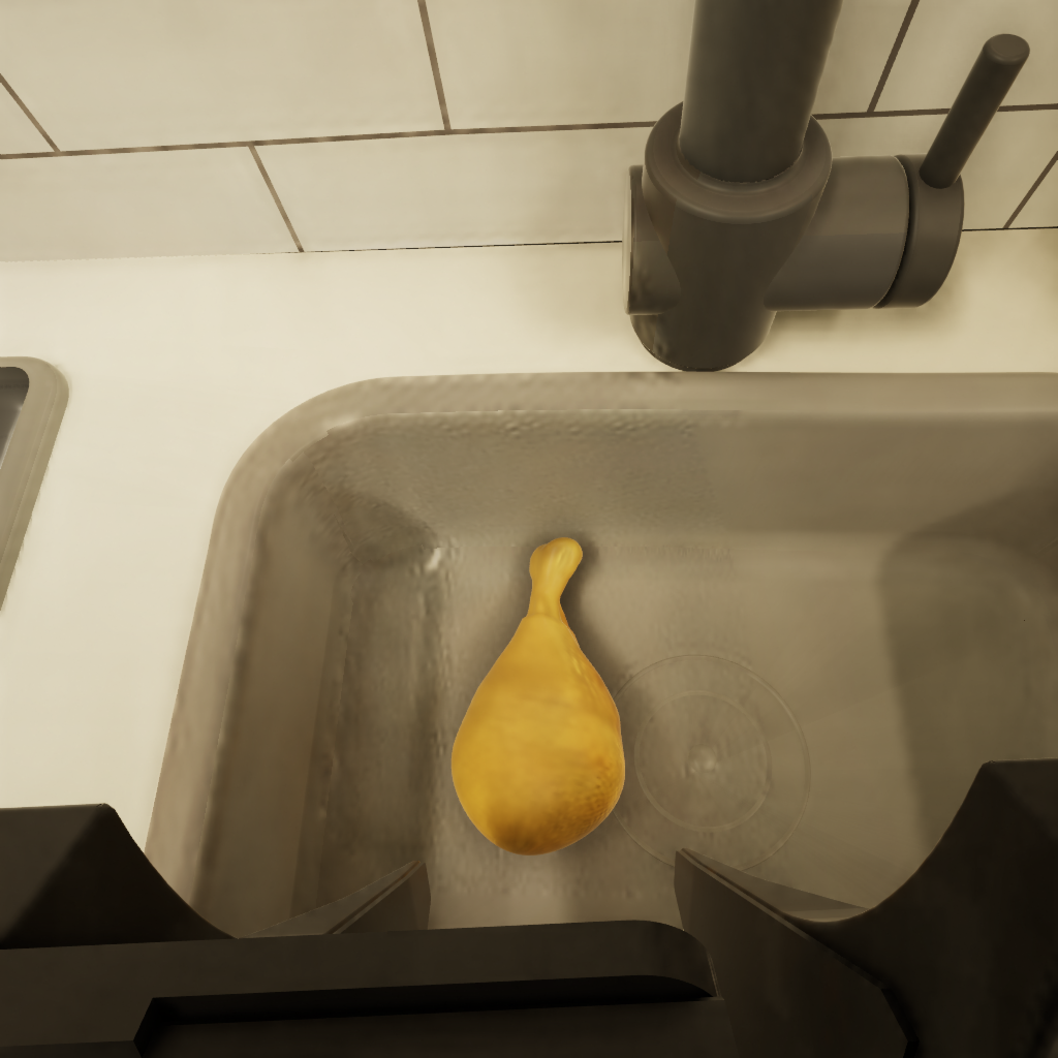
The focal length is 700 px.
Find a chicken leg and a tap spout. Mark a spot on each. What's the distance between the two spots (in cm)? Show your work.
Chicken leg: pixel (554, 774), depth ≈ 16.9 cm
Tap spout: pixel (739, 139), depth ≈ 12.6 cm
Offset across the image ≈ 13.2 cm
Depth offset = 16.9 - 12.6 = 4.3 cm
Distance = √(offset across the image² + depth offset²) = √(13.2² + 4.3²) = 13.9 cm
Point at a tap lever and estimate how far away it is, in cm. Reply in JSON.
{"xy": [937, 218], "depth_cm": 14.4}
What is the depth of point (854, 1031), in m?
0.070
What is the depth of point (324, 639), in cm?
21.5
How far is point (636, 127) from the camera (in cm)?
16.8
